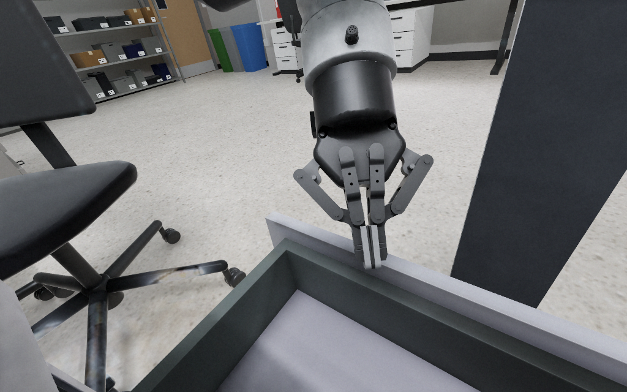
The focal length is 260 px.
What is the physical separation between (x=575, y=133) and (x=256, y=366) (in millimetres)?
474

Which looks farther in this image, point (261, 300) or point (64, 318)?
point (64, 318)

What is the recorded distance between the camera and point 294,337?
1.132ft

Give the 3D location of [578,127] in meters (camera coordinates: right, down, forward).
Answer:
(0.306, -0.079, 0.298)

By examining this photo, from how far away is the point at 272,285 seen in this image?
1.138 ft

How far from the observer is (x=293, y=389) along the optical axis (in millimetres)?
296

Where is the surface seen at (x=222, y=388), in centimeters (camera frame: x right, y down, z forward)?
(-10.8, 22.9, 30.7)

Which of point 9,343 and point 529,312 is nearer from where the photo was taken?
point 9,343

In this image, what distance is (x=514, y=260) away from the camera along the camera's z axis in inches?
16.98

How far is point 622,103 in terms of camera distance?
0.270m

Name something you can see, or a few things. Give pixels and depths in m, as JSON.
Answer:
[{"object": "office chair", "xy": [48, 79], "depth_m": 0.592}]

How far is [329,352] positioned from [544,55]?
421mm

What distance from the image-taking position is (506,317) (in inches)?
8.88

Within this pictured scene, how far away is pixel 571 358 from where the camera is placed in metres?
0.210

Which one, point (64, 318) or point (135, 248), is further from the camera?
point (135, 248)

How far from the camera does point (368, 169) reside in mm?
229

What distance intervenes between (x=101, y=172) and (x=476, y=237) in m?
0.883

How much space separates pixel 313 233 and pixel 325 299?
104mm
